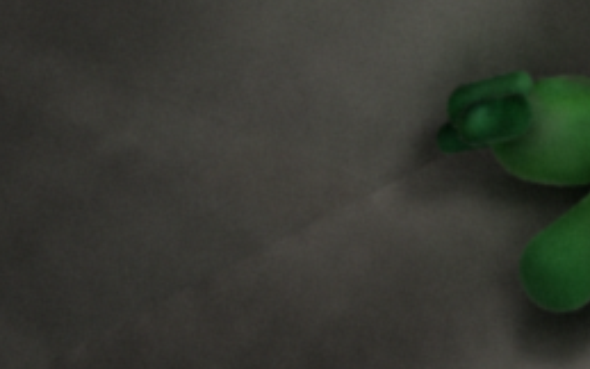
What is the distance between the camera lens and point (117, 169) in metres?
0.25

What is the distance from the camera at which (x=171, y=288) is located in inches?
10.79

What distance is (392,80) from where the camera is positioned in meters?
0.27

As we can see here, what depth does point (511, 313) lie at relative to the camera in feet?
0.76

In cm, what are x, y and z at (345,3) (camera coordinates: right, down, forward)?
(1.4, -4.9, 24.7)

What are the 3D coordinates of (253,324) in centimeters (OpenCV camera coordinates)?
(-1.1, 3.8, 25.5)

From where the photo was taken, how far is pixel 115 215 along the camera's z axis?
25.4 centimetres

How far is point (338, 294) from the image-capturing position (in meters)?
0.25

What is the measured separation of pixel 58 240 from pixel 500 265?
118 millimetres

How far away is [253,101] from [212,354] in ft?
0.23

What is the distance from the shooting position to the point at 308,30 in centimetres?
24.7

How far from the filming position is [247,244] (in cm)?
27.6

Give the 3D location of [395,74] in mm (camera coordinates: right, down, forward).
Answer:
(29, -32, 265)

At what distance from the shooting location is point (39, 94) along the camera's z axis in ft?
0.75
